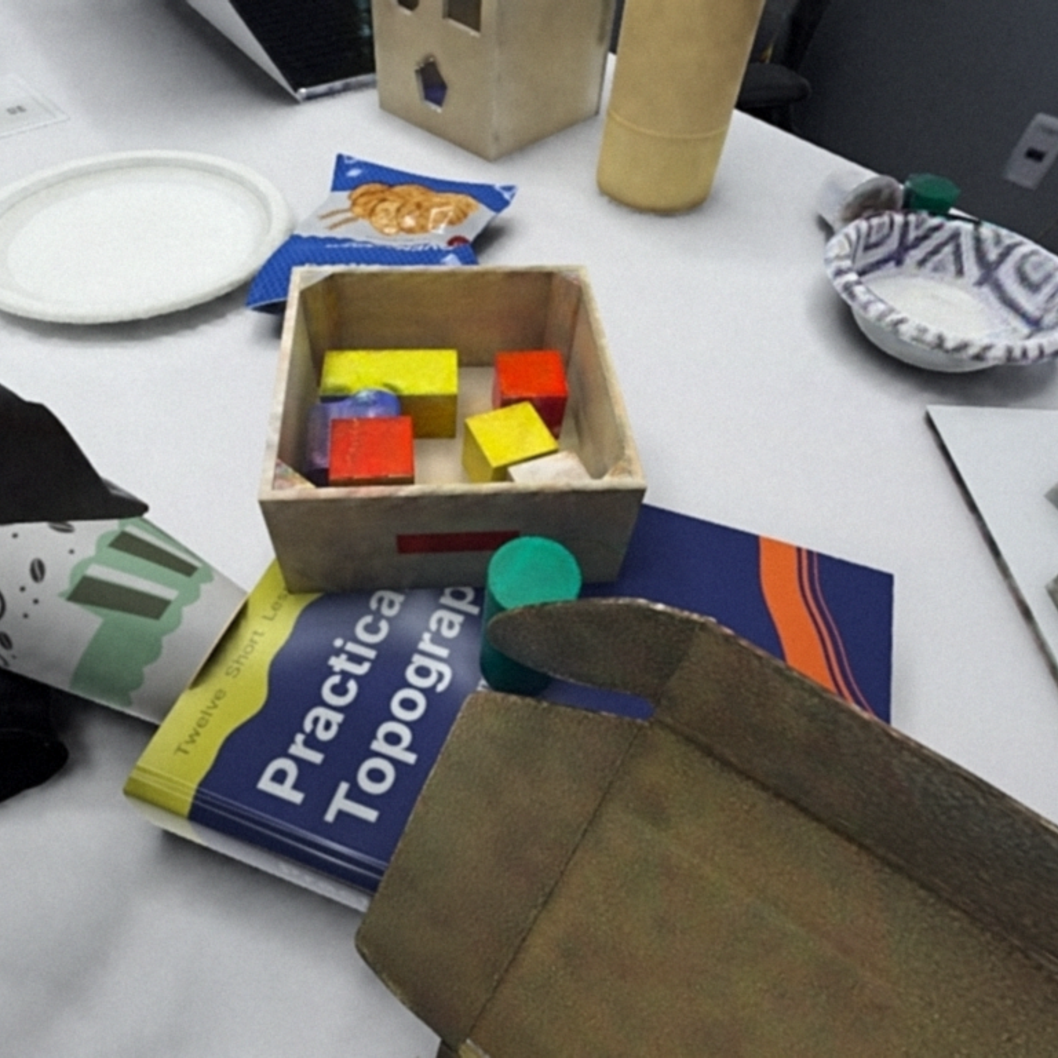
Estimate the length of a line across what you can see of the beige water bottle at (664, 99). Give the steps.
Physical size ≈ 8.7 cm
Edges: (610, 90), (732, 111)
Size in the image = sqrt((732 - 610)^2 + (111 - 90)^2) = 124 px
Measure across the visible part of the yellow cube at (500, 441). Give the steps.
Physical size ≈ 4.1 cm
Edges: (461, 463), (541, 420)
Size in the image = sqrt((541 - 461)^2 + (463 - 420)^2) = 91 px
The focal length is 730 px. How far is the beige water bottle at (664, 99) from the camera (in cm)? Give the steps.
Distance = focal length * physical size / size in the image = 730 * 8.7 / 124 = 51.2 cm
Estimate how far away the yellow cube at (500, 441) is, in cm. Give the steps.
Distance = focal length * physical size / size in the image = 730 * 4.1 / 91 = 32.9 cm
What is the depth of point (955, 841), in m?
0.126
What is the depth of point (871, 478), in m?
0.398
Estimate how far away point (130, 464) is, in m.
0.383
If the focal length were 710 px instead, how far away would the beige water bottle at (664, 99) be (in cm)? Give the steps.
Distance = focal length * physical size / size in the image = 710 * 8.7 / 124 = 49.8 cm
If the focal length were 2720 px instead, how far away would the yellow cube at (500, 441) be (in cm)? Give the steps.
Distance = focal length * physical size / size in the image = 2720 * 4.1 / 91 = 122.5 cm
